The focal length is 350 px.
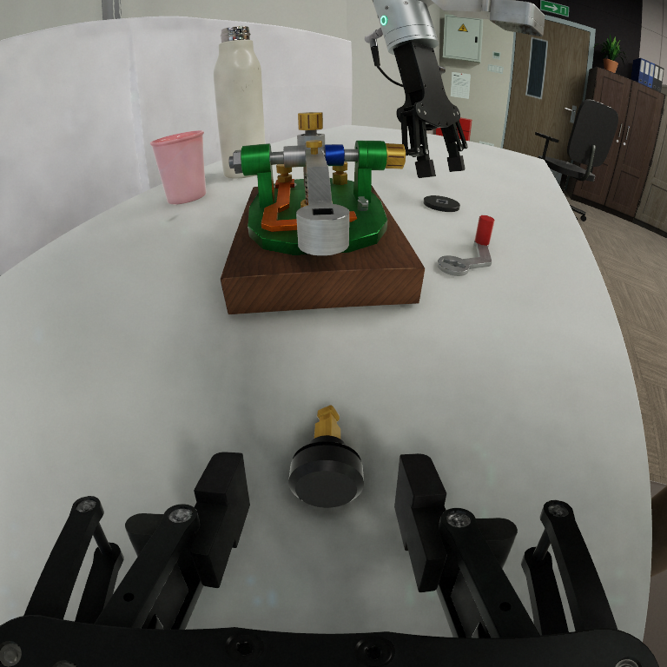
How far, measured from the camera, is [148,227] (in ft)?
1.07

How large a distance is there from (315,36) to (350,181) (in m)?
0.84

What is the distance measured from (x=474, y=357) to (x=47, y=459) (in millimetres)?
232

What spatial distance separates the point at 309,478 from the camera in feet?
0.35

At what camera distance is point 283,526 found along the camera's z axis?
11.3 centimetres

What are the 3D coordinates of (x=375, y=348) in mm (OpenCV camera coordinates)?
(23, 8, 185)

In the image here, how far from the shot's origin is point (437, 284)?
23.4cm

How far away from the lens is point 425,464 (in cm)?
7.9

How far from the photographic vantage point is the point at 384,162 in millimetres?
234

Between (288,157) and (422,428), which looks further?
(288,157)

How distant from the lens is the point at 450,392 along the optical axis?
161mm

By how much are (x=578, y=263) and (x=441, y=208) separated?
15.5 centimetres

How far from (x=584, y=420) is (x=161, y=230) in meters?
0.38

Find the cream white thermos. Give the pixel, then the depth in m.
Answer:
(236, 42), 0.324 m

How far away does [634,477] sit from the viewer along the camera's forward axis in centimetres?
11.3

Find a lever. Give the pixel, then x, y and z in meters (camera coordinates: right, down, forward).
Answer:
[321, 218], at (-0.005, -0.049, 0.142)

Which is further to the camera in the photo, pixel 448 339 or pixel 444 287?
pixel 444 287

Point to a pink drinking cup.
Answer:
[174, 148]

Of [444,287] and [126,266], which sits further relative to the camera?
[126,266]

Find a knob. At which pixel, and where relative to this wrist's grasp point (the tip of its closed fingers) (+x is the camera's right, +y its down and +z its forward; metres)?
(312, 475), offset (-0.004, 0.005, 0.021)

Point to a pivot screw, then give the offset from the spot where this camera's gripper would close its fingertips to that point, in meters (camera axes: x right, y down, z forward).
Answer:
(394, 152), offset (0.049, -0.176, 0.147)

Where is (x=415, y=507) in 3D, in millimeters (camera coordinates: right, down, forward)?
(18, 38, 68)
